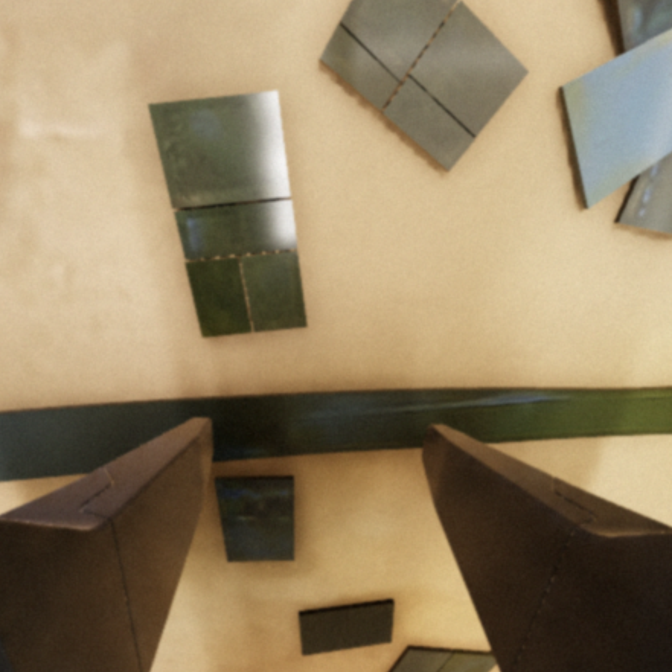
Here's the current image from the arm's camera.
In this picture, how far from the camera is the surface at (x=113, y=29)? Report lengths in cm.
10.2

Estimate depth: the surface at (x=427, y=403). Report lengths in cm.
13.1

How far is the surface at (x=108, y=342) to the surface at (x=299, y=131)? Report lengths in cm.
7.3

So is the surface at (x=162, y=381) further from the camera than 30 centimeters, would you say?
nope

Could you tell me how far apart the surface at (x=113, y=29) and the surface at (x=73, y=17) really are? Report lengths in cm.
0.8

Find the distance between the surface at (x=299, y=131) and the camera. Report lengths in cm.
11.1

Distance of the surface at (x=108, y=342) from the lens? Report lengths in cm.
11.7

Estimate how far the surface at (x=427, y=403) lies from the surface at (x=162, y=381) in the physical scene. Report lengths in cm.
8.0

